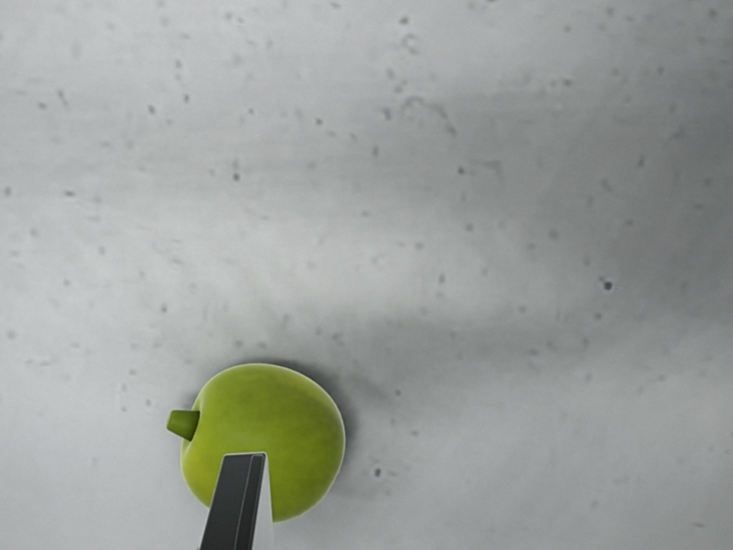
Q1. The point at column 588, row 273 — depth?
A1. 34.9 cm or so.

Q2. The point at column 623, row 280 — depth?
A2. 35.1 cm or so.

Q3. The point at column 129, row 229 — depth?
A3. 33.7 cm or so.

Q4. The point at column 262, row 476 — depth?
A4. 14.4 cm or so.

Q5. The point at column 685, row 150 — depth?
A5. 32.7 cm or so.

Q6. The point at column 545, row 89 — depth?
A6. 31.5 cm or so.

